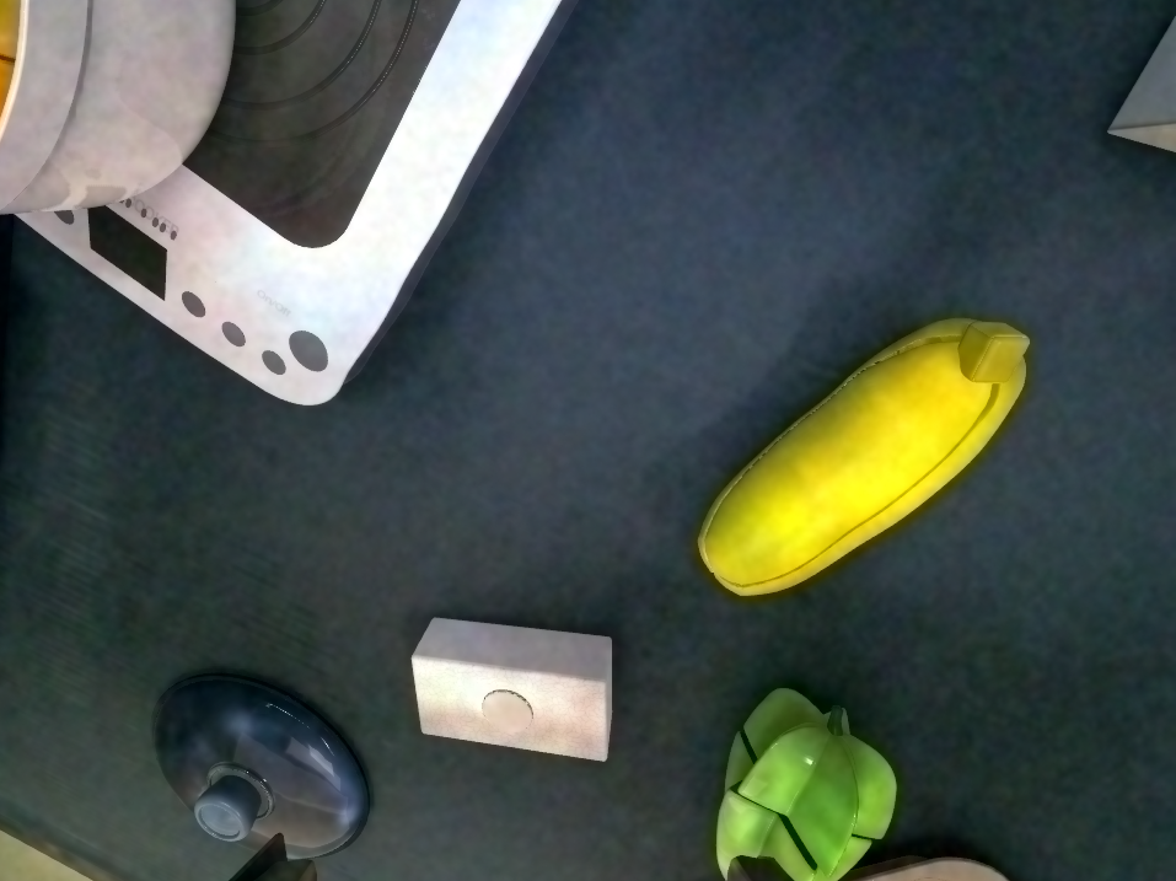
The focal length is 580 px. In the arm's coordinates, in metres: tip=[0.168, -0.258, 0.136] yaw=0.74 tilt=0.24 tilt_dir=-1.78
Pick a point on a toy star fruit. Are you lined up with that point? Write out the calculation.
Toy star fruit: at (790, 747)
Where the gripper would land: (612, 458)
Gap right in the image ≈ 0.061 m
Gap up in the image ≈ -0.080 m
Image right, in the arm's axes = (cos(yaw), sin(yaw)) = (cos(0.74), sin(0.74)) = (0.738, 0.674)
Image up, in the arm's axes = (-sin(yaw), cos(yaw)) = (-0.674, 0.738)
Move = gap right * image right + gap up * image up = 0.061 * (0.738, 0.674) + (-0.080) * (-0.674, 0.738) = (0.099, -0.018) m
New position = tip + move = (0.168, -0.258) + (0.099, -0.018) = (0.267, -0.276) m
Distance to move = sqrt(0.099^2 + (-0.018)^2) = 0.101 m
Lined up (within 0.02 m)? 0.101 >= 0.02, so no
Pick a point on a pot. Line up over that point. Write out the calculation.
Pot: at (109, 74)
Where the gripper would land: (612, 458)
Gap right in the image ≈ -0.090 m
Gap up in the image ≈ 0.106 m
Image right, in the arm's axes = (cos(yaw), sin(yaw)) = (cos(0.74), sin(0.74)) = (0.738, 0.674)
Image up, in the arm's axes = (-sin(yaw), cos(yaw)) = (-0.674, 0.738)
Move = gap right * image right + gap up * image up = -0.090 * (0.738, 0.674) + 0.106 * (-0.674, 0.738) = (-0.138, 0.018) m
New position = tip + move = (0.168, -0.258) + (-0.138, 0.018) = (0.030, -0.240) m
Distance to move = sqrt((-0.138)^2 + 0.018^2) = 0.139 m
Lined up before moving (within 0.02 m)? 0.139 >= 0.02, so no
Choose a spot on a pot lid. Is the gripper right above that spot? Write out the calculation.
Pot lid: at (296, 775)
Where the gripper would land: (612, 458)
Gap right in the image ≈ -0.135 m
Gap up in the image ≈ -0.164 m
Image right, in the arm's axes = (cos(yaw), sin(yaw)) = (cos(0.74), sin(0.74)) = (0.738, 0.674)
Image up, in the arm's axes = (-sin(yaw), cos(yaw)) = (-0.674, 0.738)
Move = gap right * image right + gap up * image up = -0.135 * (0.738, 0.674) + (-0.164) * (-0.674, 0.738) = (0.011, -0.212) m
New position = tip + move = (0.168, -0.258) + (0.011, -0.212) = (0.179, -0.470) m
Distance to move = sqrt(0.011^2 + (-0.212)^2) = 0.212 m
Lined up (within 0.02 m)? 0.212 >= 0.02, so no
